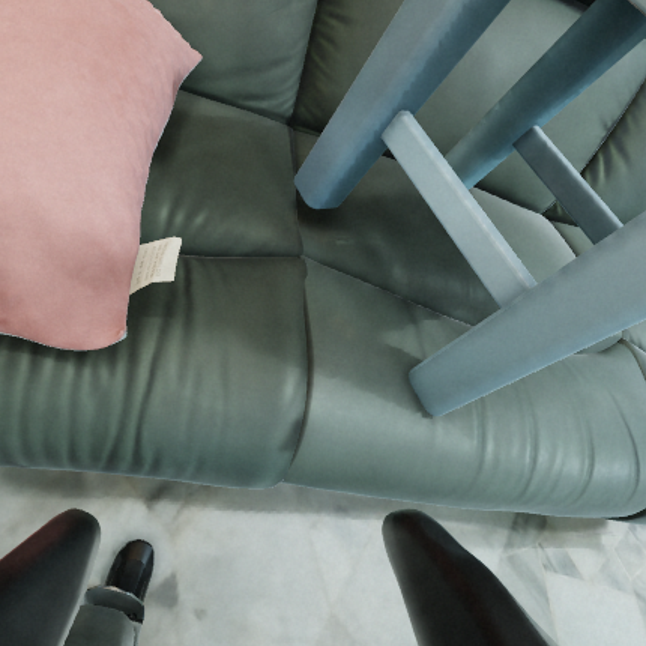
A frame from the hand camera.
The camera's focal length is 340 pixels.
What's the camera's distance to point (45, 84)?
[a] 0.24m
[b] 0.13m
[a] 0.24m
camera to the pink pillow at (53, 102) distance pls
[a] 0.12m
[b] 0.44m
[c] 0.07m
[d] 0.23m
[d] 0.23m
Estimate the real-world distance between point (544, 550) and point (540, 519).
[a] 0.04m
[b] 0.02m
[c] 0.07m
[c] 0.07m
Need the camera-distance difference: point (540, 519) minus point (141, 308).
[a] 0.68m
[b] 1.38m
[a] 0.68m
